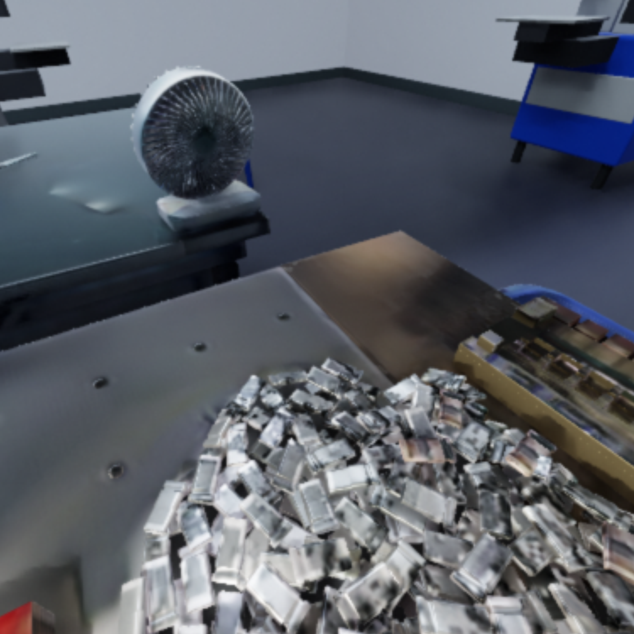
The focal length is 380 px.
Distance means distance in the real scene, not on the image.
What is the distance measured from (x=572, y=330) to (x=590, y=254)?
1929mm

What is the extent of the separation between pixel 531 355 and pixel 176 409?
159 mm

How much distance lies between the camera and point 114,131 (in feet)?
2.42

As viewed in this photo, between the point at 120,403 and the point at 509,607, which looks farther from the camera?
the point at 120,403

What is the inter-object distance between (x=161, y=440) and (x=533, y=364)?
159 mm

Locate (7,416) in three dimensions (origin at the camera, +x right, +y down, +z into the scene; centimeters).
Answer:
(-13.9, 4.4, 15.3)

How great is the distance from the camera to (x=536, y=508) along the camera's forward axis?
0.12 meters

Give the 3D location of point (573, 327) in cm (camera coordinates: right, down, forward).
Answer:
(11.9, 0.4, 19.9)

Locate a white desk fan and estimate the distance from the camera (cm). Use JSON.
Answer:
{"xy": [207, 151], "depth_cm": 40.1}

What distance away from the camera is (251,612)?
11.0cm

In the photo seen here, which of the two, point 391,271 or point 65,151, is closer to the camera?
point 391,271

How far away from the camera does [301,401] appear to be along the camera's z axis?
160mm

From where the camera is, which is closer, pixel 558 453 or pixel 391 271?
pixel 558 453

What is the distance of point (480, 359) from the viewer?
0.18 metres

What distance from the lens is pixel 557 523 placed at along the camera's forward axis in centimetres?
12.2

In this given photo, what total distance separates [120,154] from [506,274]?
1.51m

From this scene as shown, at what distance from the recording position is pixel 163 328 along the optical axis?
20.0 cm

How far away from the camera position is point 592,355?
0.18 metres
